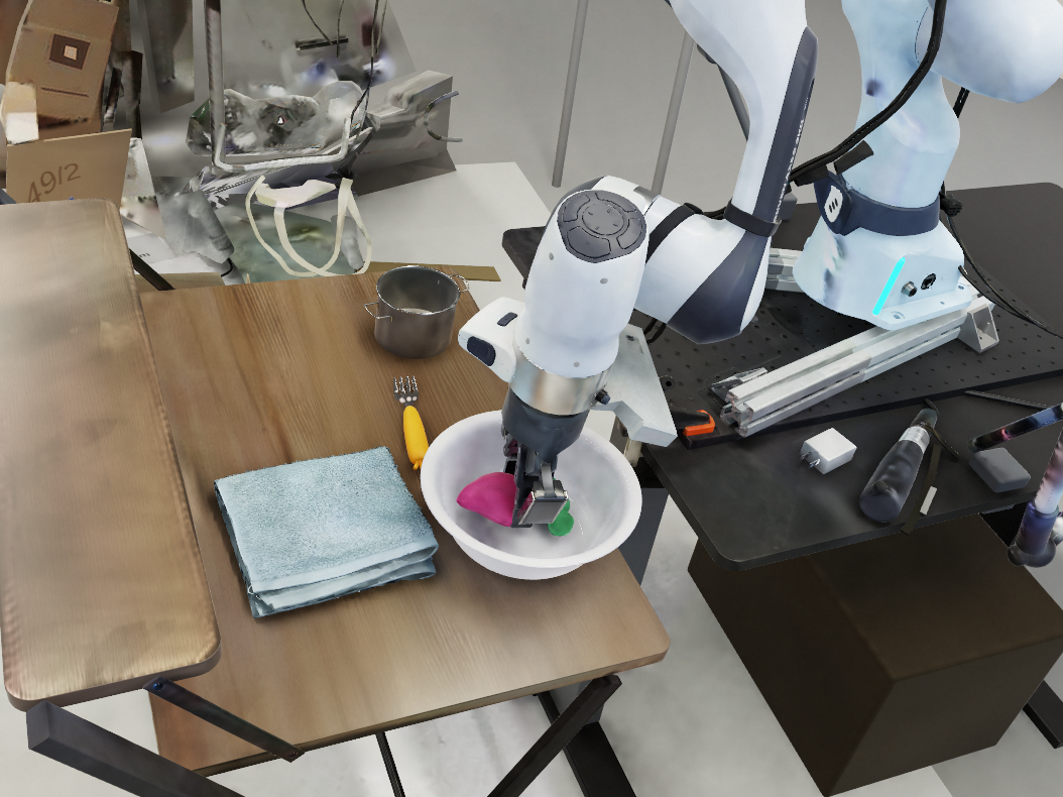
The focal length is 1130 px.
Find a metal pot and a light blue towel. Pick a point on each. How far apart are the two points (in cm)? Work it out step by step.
Metal pot: pixel (402, 301), depth ≈ 133.7 cm
Light blue towel: pixel (276, 527), depth ≈ 103.0 cm
Gap across the image ≈ 24.6 cm
Depth gap = 133.7 − 103.0 = 30.7 cm
Distance = √(gap across the image² + depth gap²) = √(24.6² + 30.7²) = 39.3 cm
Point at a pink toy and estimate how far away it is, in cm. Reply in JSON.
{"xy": [498, 497], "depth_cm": 106.7}
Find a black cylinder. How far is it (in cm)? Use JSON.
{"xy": [877, 493], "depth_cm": 113.0}
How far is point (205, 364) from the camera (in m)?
1.22
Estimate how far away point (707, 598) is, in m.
1.99
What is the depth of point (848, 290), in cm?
130.3
